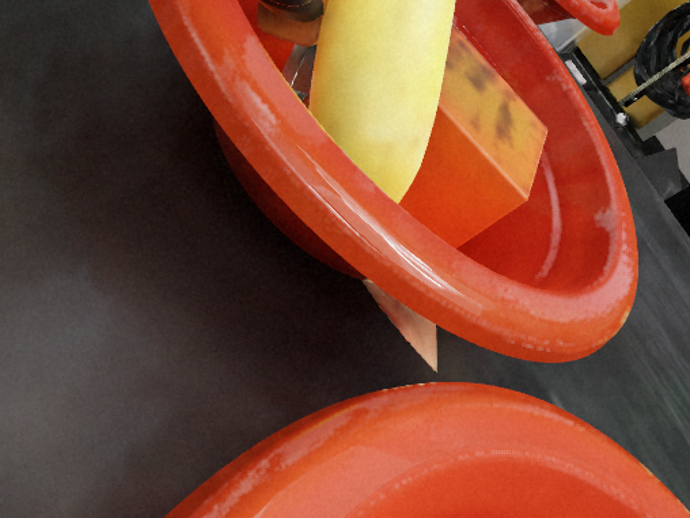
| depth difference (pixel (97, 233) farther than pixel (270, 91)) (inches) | 1.1 |
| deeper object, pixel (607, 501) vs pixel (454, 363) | pixel (454, 363) |
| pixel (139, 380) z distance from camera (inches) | 5.1 |
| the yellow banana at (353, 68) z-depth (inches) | 5.3 |
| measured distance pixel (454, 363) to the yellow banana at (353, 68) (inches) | 3.9 |
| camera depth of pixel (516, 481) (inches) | 4.4 |
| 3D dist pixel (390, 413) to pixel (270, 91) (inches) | 2.3 |
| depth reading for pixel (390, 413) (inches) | 3.7 |
